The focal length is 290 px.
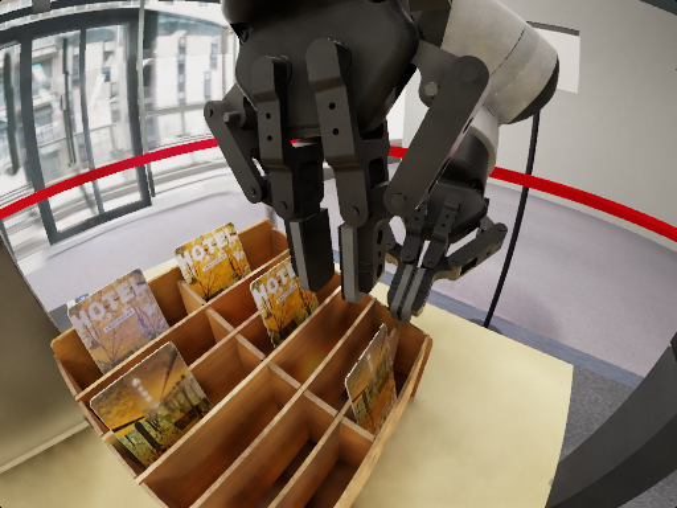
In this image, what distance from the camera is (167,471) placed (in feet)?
0.304

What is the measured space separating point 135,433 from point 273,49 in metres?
0.181

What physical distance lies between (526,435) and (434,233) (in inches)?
8.35

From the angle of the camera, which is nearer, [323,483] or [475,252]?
[323,483]

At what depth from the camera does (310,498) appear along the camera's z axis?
5.53 inches

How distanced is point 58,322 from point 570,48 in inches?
58.02

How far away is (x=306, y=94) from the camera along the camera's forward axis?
3.80 inches

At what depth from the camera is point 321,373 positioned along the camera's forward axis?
6.40 inches

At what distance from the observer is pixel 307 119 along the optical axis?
10.1 cm

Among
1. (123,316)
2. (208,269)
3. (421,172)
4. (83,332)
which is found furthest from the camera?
(208,269)

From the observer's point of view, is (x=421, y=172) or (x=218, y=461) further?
(x=218, y=461)

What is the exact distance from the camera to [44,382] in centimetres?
11.5

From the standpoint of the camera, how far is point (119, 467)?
0.150 meters

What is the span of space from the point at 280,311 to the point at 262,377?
0.049 metres

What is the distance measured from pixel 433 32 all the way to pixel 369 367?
0.924 feet

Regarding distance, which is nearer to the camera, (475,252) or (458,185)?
(475,252)

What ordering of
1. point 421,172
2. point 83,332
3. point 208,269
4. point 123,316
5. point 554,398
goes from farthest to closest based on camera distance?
point 554,398 → point 208,269 → point 123,316 → point 83,332 → point 421,172

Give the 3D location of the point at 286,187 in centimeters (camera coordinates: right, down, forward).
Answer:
(-2.2, -2.8, 11.8)

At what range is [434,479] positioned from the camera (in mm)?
173

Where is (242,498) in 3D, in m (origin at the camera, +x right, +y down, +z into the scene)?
(-0.052, 0.132, 0.113)

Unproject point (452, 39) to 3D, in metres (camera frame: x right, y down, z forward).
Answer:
(0.105, -0.197, 0.201)

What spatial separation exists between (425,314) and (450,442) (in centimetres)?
17.8

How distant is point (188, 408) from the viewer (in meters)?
0.124
